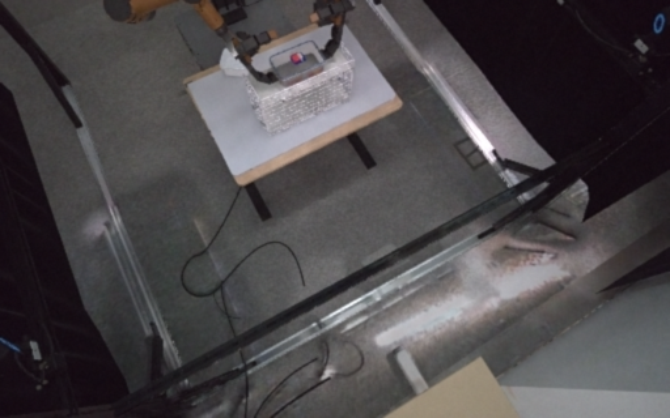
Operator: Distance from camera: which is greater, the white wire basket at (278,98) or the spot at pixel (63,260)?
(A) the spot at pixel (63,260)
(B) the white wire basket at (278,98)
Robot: (A)
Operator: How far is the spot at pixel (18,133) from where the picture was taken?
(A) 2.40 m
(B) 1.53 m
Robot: (A)
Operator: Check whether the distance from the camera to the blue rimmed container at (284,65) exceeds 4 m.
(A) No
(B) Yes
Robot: (A)
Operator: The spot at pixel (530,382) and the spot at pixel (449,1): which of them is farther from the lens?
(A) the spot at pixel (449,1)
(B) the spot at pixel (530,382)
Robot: (A)
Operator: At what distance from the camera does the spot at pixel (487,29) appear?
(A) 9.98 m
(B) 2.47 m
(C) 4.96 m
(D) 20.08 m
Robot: (B)
